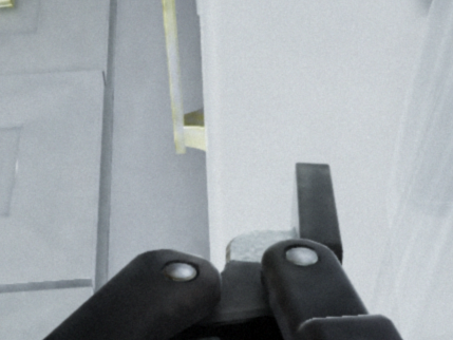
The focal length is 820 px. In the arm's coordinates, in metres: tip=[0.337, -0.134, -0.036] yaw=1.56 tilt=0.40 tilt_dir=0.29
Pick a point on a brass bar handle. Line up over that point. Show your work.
Brass bar handle: pixel (193, 126)
Spot straight below the gripper: (358, 54)
Offset right in the picture ≈ -0.035 m
Offset up in the picture ≈ -0.154 m
Picture right, in the arm's axes = (cos(yaw), sin(yaw)) = (cos(1.56), sin(1.56)) = (0.011, 1.000)
Picture up, in the arm's axes = (-sin(yaw), cos(yaw)) = (-1.000, 0.011)
Move = offset right × picture right + offset up × picture up = -0.035 × (0.011, 1.000) + (-0.154) × (-1.000, 0.011) = (0.154, -0.037) m
Goal = tip + move = (0.337, -0.134) + (0.154, -0.037) = (0.491, -0.171) m
Distance to move = √(0.154² + (-0.037)²) = 0.158 m
Lined up to begin with (within 0.02 m)? 0.158 ≥ 0.02, so no
